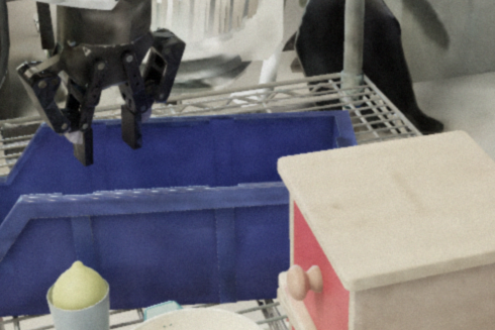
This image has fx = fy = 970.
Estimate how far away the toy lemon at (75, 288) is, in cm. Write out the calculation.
True size ≈ 3.6 cm
Endpoints: (61, 275), (92, 305)
Apparent size = √((92 - 61)² + (305 - 275)²) = 43 px
Distance = focal length · true size / apparent size = 970 · 3.6 / 43 = 81.2 cm
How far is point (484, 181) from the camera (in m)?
0.67
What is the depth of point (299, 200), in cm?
64.0
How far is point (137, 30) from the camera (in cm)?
76.1
